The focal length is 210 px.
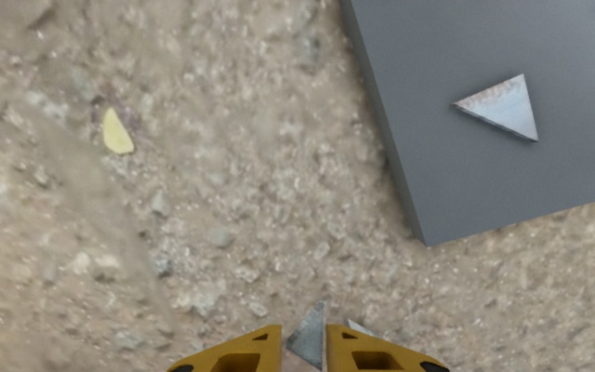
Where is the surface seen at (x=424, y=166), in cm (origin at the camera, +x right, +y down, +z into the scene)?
(6.1, -0.9, 10.2)

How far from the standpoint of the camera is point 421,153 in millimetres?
101

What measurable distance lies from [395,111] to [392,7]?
44 millimetres

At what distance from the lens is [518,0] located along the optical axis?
91 mm

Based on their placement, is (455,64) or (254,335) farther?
(455,64)

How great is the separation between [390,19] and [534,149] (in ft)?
0.300

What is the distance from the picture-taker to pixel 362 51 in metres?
0.099

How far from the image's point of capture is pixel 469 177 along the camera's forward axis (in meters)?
0.102

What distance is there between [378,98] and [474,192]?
0.066 m

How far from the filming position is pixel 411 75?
96 millimetres

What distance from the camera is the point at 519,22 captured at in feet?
0.304

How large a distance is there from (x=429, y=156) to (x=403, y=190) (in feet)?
0.066

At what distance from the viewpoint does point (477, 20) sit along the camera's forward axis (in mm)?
93

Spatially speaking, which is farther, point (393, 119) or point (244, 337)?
point (393, 119)

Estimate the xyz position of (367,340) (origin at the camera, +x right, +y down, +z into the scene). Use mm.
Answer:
(21, 46, 63)

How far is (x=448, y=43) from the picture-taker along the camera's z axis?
0.094 m

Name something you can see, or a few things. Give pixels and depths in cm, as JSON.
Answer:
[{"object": "steel triangle offcut", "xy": [296, 343], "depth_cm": 7.5}]
